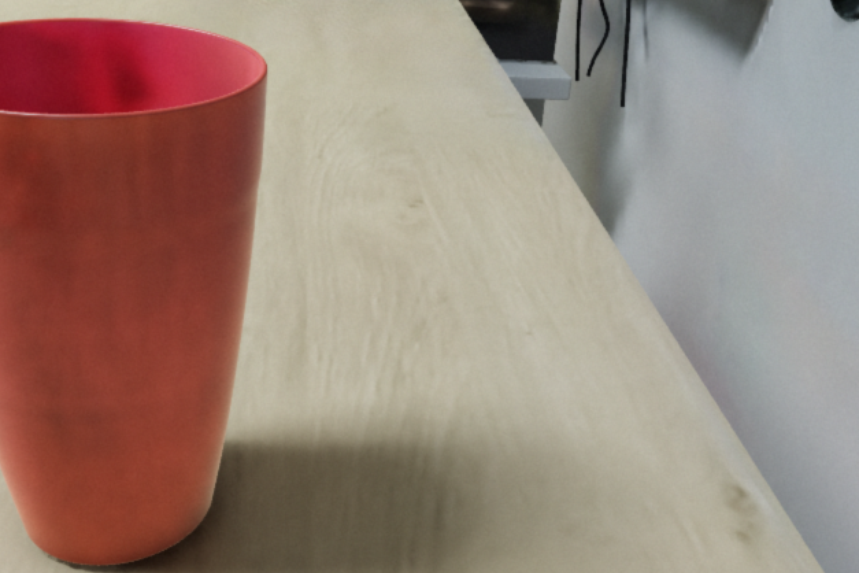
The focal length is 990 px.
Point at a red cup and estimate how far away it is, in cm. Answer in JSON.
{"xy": [69, 355], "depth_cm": 22.3}
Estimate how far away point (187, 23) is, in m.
0.779
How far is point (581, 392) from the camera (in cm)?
36.4
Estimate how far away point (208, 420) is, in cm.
25.8
